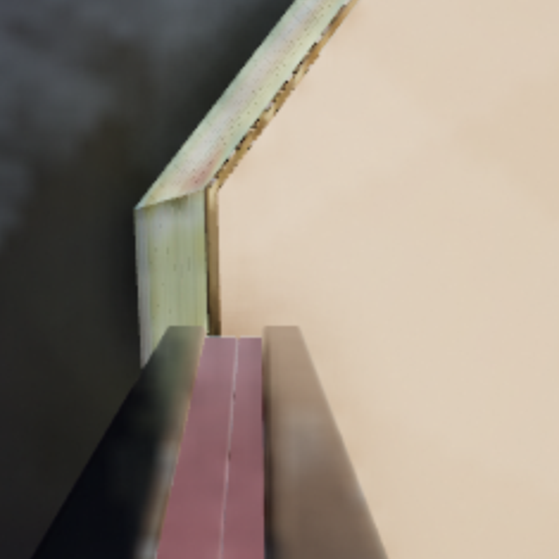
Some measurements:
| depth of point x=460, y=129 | 3.7 inches |
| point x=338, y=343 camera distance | 3.5 inches |
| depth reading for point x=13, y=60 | 4.1 inches |
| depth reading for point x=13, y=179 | 4.2 inches |
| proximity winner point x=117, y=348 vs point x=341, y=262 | Point x=341, y=262 |
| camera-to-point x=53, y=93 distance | 4.3 inches |
